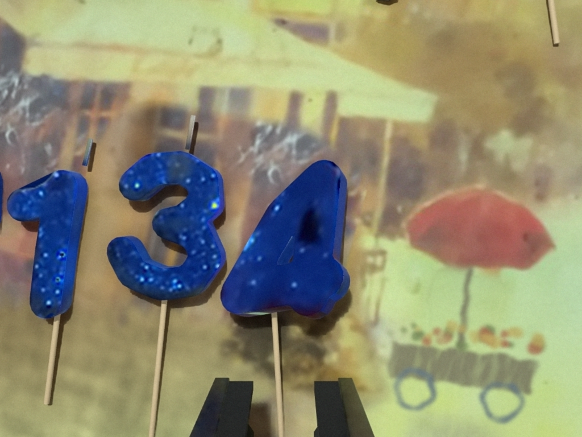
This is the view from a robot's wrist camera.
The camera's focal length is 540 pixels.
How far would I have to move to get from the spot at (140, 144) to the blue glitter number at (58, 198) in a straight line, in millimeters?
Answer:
Looks like 35 mm.
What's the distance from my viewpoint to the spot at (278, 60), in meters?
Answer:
It's roughly 0.199 m from the lens.
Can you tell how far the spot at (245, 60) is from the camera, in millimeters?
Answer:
Depth: 200 mm.
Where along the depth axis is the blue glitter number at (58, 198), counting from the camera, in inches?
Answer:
It's roughly 7.7 in from the lens.
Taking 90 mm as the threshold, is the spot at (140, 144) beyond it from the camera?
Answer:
yes
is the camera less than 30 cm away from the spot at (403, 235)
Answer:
yes
